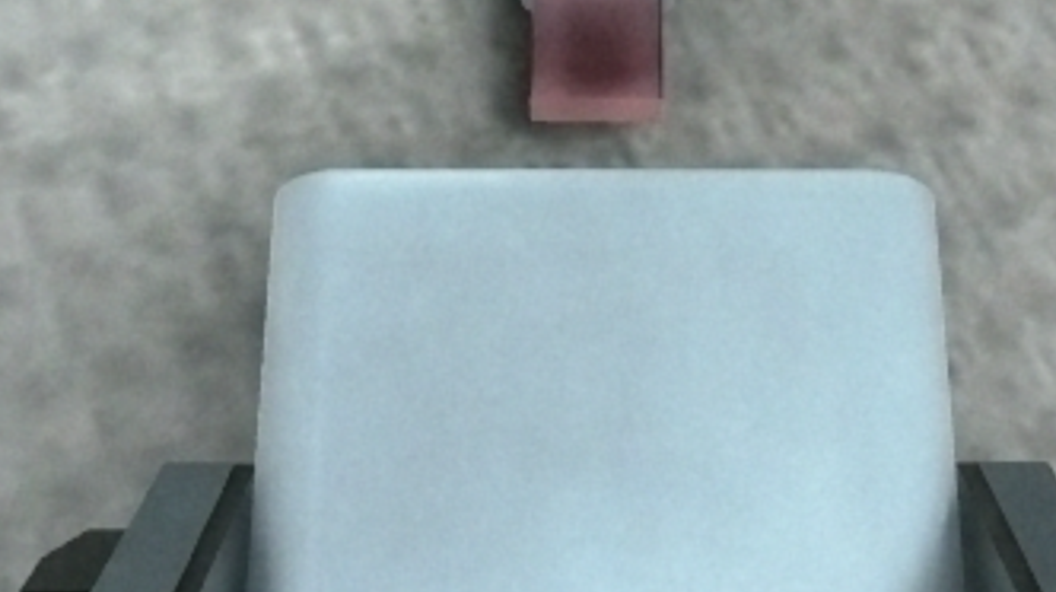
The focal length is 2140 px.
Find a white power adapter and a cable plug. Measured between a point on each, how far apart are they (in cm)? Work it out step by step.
White power adapter: at (548, 485), depth ≈ 14.5 cm
Cable plug: at (612, 1), depth ≈ 19.7 cm
Difference in the image plane ≈ 3.8 cm
Depth difference = 19.7 − 14.5 = 5.2 cm
Distance = √(difference in the image plane² + depth difference²) = √(3.8² + 5.2²) = 6.4 cm
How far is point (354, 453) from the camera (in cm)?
14.6
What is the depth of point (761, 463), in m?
0.146
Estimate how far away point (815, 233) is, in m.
0.154
